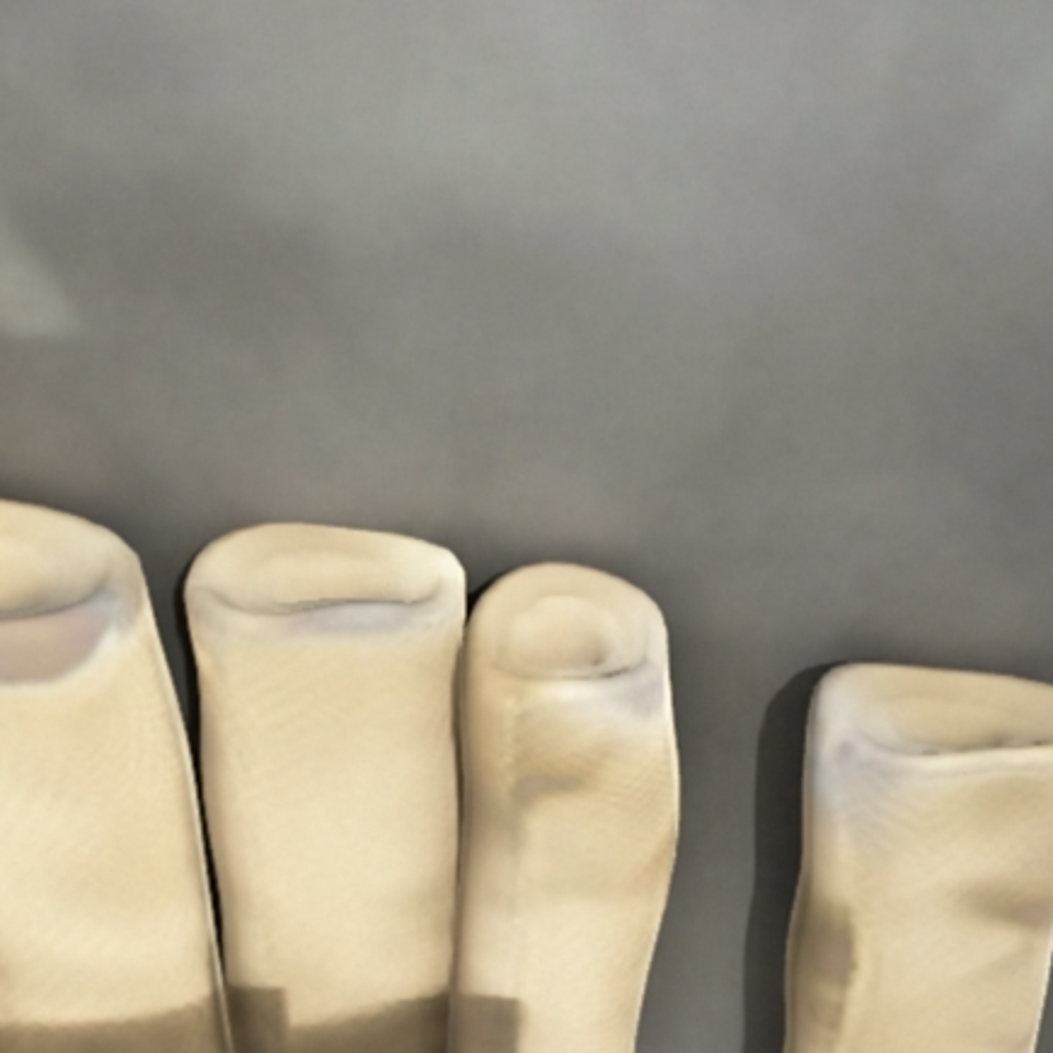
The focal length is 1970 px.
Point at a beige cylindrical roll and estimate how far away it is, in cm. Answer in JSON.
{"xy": [952, 979], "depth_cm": 21.8}
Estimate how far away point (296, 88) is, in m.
0.168
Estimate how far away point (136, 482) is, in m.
0.195
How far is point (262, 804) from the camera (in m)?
0.204
